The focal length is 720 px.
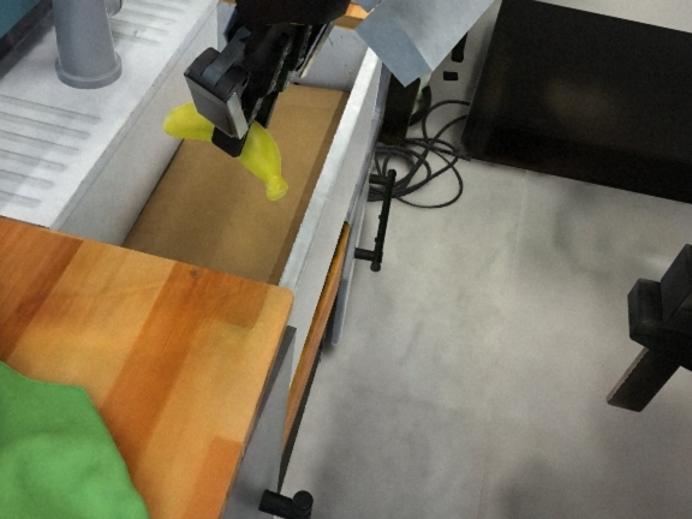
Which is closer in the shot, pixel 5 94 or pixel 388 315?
pixel 5 94

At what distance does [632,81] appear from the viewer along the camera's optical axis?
1.515 meters

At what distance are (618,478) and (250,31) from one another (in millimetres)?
873

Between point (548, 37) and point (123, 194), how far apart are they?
50.52 inches

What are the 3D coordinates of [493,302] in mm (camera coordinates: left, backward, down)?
(-243, -1198, 71)

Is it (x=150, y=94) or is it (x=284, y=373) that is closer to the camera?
(x=284, y=373)

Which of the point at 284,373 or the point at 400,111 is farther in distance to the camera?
the point at 400,111

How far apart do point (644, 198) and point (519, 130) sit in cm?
28.8

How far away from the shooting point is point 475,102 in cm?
139.9

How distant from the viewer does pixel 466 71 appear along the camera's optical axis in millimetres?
1644

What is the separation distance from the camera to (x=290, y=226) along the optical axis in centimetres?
58.2

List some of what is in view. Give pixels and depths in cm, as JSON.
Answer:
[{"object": "yellow banana", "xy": [262, 161], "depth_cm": 47.9}]

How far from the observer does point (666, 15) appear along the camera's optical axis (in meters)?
1.931

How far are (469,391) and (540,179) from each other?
0.530 m

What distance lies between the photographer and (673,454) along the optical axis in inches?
41.29

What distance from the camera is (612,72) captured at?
1.528m

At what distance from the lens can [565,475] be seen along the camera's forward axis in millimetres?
1006

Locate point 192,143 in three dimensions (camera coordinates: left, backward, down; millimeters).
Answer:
(142, -663, -108)
